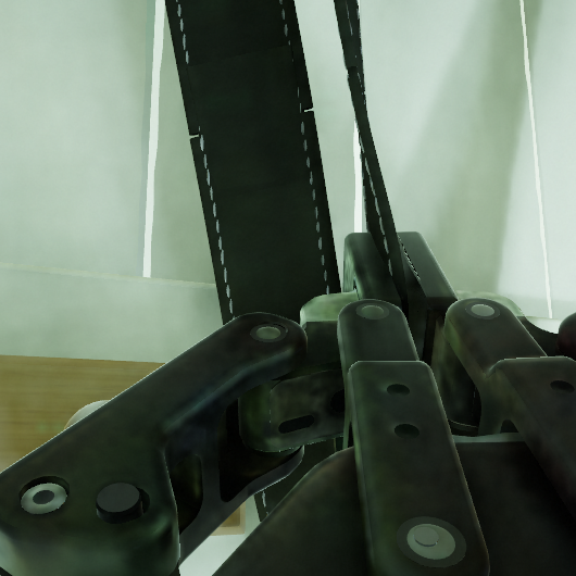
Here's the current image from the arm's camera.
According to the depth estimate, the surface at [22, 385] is 168 mm from the camera.
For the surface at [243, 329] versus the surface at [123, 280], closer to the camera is the surface at [243, 329].
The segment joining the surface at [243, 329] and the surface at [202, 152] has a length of 68 mm.
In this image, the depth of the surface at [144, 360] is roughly 195 mm.
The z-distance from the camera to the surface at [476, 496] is 91 mm.
